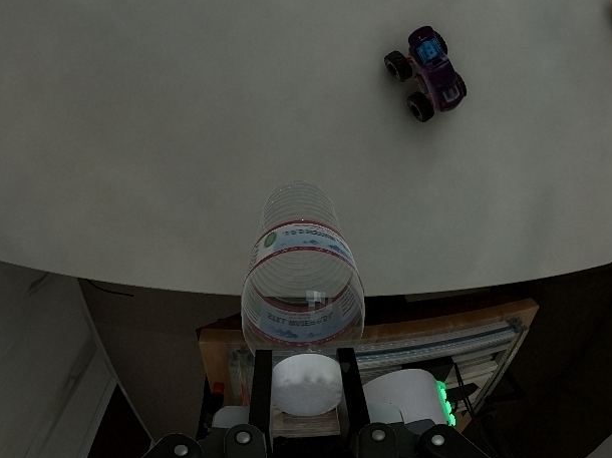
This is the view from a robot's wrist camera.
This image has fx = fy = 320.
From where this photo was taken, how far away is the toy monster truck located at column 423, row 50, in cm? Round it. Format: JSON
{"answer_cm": 21}
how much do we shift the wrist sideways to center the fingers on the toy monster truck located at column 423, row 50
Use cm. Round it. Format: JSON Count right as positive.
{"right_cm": 10}
